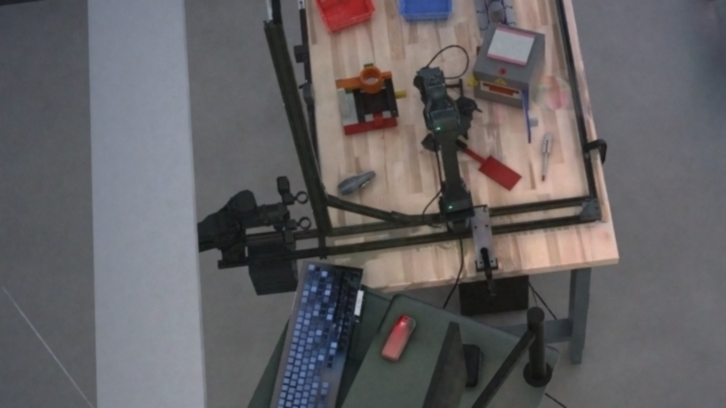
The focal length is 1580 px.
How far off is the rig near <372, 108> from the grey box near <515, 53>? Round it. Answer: Roughly 0.4 meters.
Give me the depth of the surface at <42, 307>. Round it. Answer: Roughly 5.2 meters.
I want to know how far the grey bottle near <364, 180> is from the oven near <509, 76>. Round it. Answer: Roughly 0.5 meters.
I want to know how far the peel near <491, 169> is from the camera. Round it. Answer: Roughly 4.4 meters.
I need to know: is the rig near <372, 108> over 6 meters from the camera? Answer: No.
